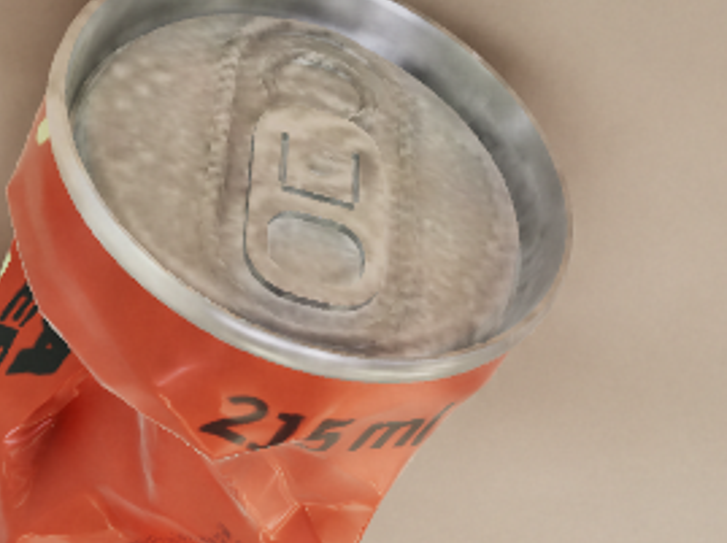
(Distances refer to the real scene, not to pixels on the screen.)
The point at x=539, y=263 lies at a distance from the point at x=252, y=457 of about 3.4cm.
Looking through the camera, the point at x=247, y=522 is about 17.8cm away.
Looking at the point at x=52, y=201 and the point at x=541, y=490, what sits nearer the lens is the point at x=52, y=201.
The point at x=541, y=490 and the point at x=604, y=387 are 2.4cm apart.
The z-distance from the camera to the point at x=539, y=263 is 17.5cm.
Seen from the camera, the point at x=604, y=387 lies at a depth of 23.2cm.
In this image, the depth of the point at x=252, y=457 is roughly 16.7cm.
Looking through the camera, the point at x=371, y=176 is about 17.2cm away.
